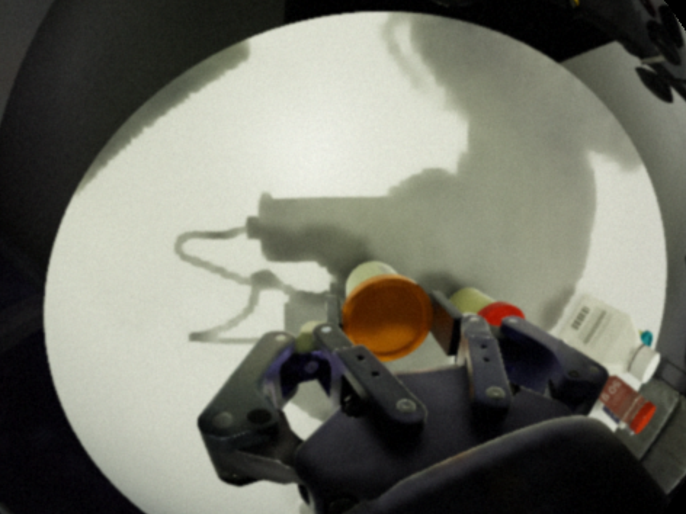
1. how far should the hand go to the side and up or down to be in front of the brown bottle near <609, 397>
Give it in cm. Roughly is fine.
Right by 34 centimetres, down by 17 centimetres.
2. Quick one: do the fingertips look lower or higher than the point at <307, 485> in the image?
The fingertips are higher in the image.
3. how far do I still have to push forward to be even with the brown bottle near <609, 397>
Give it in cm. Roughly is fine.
Around 1 centimetre.
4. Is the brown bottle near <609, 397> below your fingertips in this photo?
Yes.
